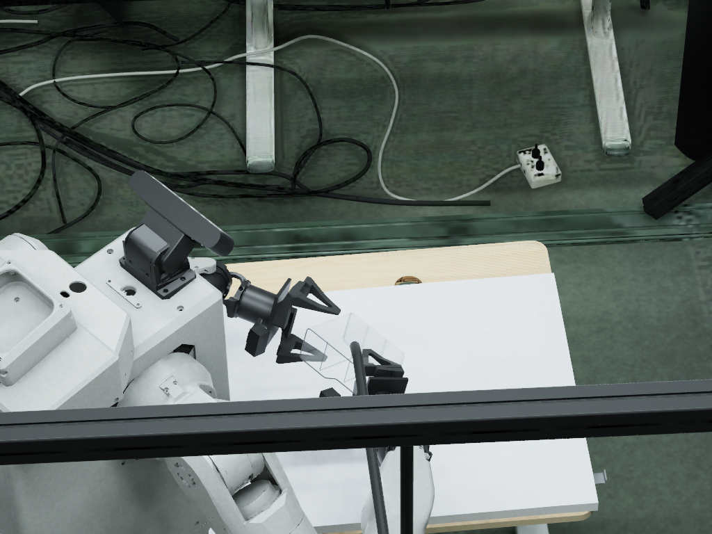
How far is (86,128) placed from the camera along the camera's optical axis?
19.334ft

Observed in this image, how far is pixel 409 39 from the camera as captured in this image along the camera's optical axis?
19.893 ft

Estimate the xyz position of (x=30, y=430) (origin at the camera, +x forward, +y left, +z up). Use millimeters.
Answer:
(2766, 329, -165)

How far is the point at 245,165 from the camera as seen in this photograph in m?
5.815

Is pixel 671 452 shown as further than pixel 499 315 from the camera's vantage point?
Yes

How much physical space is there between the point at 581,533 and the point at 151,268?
5.517 ft

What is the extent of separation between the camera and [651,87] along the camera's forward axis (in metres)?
5.953

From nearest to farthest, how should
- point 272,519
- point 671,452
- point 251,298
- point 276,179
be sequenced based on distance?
point 272,519 < point 251,298 < point 671,452 < point 276,179

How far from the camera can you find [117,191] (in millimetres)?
5769

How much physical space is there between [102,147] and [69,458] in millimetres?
3038

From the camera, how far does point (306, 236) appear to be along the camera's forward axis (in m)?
5.651

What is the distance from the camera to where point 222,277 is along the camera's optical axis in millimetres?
4420

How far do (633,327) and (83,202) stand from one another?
1183 millimetres

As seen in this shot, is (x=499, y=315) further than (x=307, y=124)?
No

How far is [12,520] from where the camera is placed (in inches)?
147.25

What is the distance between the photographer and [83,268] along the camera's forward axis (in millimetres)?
3791

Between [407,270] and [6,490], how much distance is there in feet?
4.110

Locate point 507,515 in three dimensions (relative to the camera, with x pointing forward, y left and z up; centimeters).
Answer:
(441.1, -24.3, -40.0)

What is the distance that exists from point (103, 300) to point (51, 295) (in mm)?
98

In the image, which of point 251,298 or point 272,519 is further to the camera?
point 251,298

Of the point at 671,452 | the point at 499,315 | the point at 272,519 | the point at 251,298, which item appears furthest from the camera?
the point at 671,452

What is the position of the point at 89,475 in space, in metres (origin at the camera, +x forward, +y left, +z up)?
(3.772, 0.367, -0.287)

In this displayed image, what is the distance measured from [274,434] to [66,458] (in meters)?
0.214
